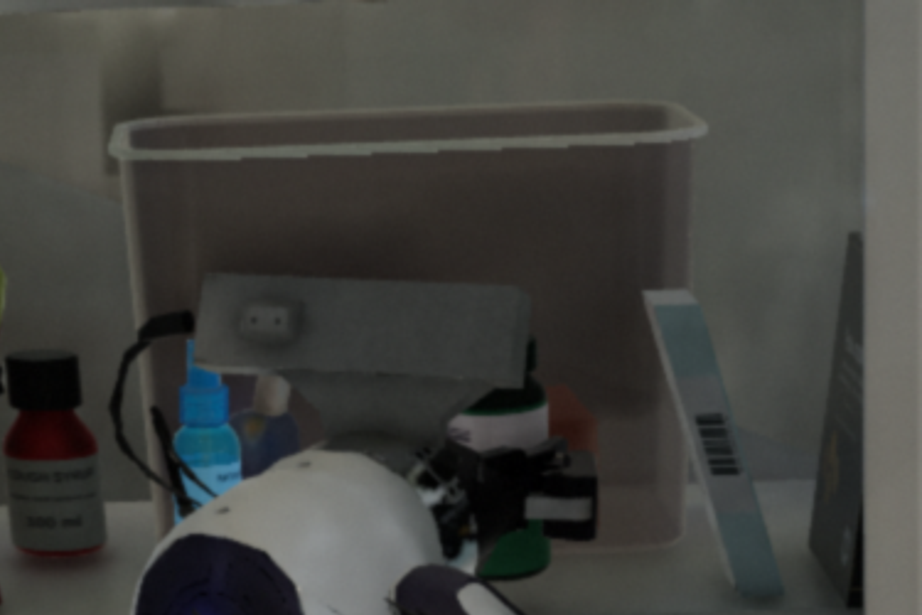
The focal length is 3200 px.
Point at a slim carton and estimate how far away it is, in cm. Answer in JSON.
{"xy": [674, 345], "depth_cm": 143.4}
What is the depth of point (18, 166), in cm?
166.8
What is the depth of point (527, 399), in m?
1.406
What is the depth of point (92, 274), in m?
1.679
